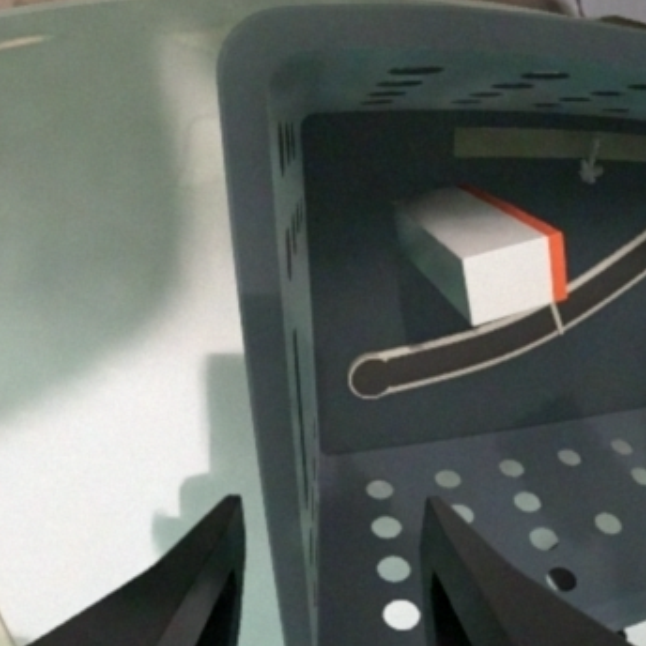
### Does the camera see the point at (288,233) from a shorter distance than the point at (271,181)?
No.

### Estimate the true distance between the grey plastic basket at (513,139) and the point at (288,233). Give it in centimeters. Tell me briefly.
About 12.1 cm, straight-line.

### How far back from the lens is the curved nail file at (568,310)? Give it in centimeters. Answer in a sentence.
The curved nail file at (568,310) sits about 24.4 cm away.

